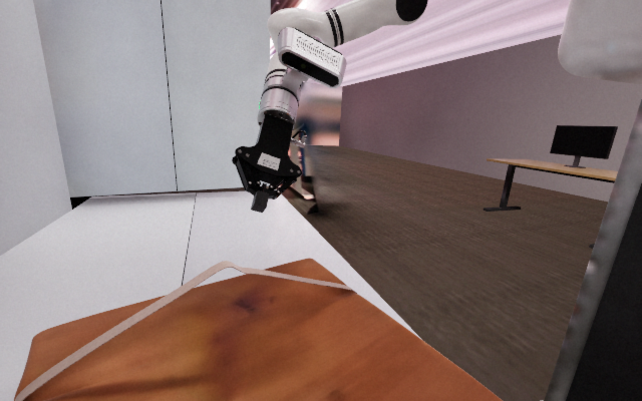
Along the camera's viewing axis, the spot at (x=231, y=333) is 252 millimeters out.
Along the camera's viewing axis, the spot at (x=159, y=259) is 689 millimeters out.
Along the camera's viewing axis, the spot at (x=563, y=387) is 538 millimeters out.
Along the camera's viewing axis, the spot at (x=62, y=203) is 948 millimeters out.
